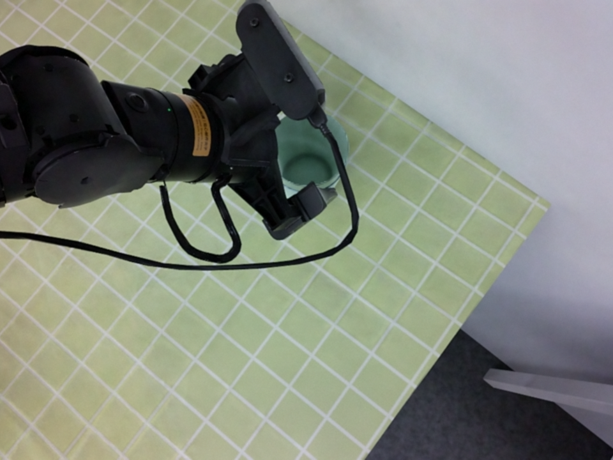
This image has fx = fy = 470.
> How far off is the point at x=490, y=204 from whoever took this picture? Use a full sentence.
In camera coordinates, the point at x=490, y=204 has a depth of 52.5 centimetres.
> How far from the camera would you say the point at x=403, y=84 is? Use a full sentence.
Judging by eye, the point at x=403, y=84 is 52.4 centimetres from the camera.
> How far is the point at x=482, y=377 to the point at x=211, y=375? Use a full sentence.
Taking depth into account, the point at x=482, y=377 and the point at x=211, y=375 are 92.0 centimetres apart.
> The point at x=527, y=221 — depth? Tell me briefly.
The point at x=527, y=221 is at a depth of 52.1 centimetres.
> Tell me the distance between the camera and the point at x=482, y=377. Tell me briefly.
The depth of the point at x=482, y=377 is 120.0 centimetres.
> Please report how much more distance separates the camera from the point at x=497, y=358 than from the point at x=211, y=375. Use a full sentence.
Along the depth axis, the point at x=497, y=358 lies beyond the point at x=211, y=375 by 73.0 centimetres.
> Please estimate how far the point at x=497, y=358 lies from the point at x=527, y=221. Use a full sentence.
A straight line from the point at x=497, y=358 to the point at x=527, y=221 would be 80.2 centimetres long.
